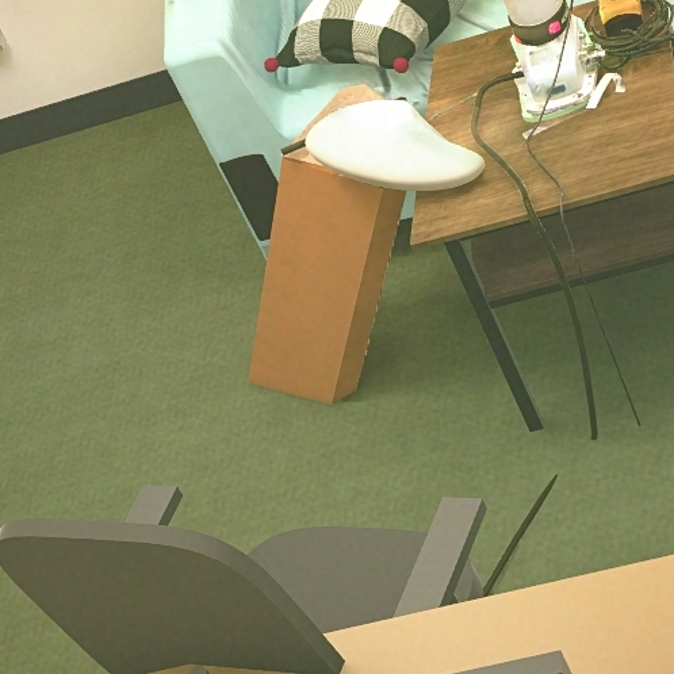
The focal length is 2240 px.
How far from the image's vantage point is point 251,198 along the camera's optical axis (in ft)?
16.768

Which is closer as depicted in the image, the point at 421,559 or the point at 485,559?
the point at 421,559

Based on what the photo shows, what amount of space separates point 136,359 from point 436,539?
1890 mm

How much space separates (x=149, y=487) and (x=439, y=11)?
4.867ft

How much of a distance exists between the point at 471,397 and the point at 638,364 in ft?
1.196

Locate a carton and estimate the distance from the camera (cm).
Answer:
[311, 218], 462.7 cm

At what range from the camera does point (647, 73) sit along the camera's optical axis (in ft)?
14.414

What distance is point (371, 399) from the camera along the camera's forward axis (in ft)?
16.019

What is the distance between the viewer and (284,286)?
4.802 metres

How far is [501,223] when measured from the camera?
424.1cm

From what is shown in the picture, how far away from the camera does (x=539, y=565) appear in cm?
436.3

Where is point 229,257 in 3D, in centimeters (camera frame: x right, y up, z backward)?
(-26.1, 19.2, -543.8)

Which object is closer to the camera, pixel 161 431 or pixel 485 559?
pixel 485 559

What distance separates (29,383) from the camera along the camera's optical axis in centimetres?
537.4

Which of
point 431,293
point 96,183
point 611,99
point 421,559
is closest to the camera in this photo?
point 421,559

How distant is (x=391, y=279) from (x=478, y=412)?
1.767 feet

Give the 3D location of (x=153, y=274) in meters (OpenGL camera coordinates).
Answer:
(-0.450, 0.154, -5.504)

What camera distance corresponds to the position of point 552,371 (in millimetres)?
4736
